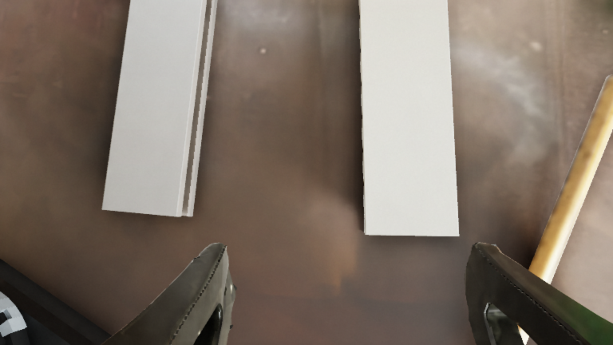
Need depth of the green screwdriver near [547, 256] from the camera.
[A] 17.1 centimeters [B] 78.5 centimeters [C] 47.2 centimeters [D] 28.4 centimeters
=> A
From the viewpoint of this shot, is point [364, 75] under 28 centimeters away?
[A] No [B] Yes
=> B
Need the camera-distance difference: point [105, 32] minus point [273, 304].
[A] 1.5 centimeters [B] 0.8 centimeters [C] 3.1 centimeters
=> C
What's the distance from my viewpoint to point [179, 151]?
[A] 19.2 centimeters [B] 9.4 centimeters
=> A
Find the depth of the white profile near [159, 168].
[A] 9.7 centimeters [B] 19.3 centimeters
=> B
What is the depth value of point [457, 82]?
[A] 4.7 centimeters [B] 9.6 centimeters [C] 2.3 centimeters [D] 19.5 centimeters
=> D
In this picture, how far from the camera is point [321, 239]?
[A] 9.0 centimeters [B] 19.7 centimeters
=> B
